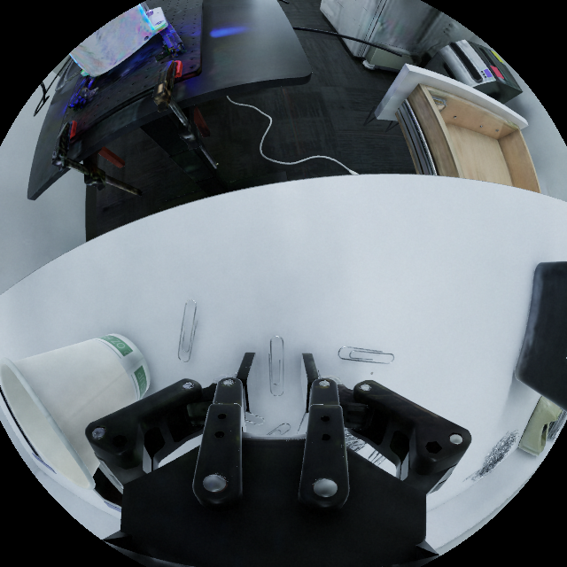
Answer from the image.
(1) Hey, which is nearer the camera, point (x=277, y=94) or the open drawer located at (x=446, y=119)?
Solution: the open drawer located at (x=446, y=119)
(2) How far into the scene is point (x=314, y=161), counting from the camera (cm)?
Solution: roughly 93.9 centimeters
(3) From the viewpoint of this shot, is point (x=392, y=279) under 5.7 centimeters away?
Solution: no
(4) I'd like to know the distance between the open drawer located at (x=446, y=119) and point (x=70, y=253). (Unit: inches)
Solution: roughly 24.7 inches
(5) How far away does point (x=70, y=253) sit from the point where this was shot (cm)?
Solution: roughly 13.2 centimeters
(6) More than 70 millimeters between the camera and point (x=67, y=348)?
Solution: yes
